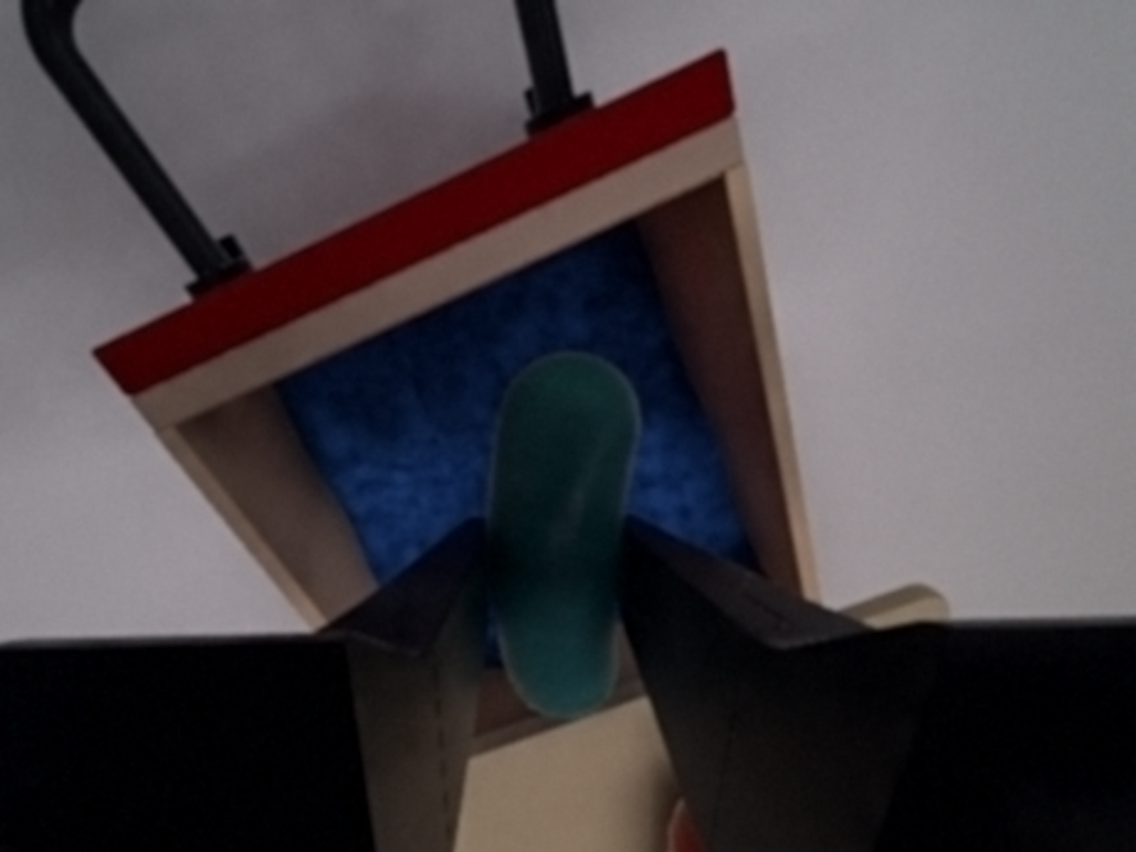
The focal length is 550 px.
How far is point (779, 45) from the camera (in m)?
0.161
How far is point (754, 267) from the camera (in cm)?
9.4
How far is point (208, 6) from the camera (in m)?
0.142
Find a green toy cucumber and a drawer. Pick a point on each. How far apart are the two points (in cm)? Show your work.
Green toy cucumber: pixel (544, 586), depth ≈ 8.9 cm
Drawer: pixel (218, 386), depth ≈ 9.3 cm
Difference in the image plane ≈ 6.4 cm
Depth difference = 9.3 − 8.9 = 0.4 cm
Total distance = √(difference in the image plane² + depth difference²) = √(6.4² + 0.4²) = 6.4 cm
